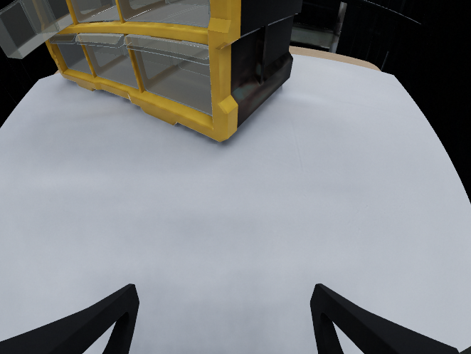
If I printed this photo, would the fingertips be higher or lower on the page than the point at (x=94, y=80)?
lower

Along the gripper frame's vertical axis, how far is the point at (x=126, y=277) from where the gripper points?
3.9 cm down

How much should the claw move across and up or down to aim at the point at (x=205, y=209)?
1.7 cm left, 0.0 cm up

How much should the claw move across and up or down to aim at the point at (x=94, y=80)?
20.1 cm left, 14.7 cm up

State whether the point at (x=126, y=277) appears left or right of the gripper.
left

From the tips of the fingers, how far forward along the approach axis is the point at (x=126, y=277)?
approximately 5.4 cm

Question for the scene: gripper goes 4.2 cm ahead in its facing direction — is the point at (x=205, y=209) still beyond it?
yes

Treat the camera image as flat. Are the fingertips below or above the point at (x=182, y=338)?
above

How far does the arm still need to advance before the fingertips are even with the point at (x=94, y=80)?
approximately 25.6 cm

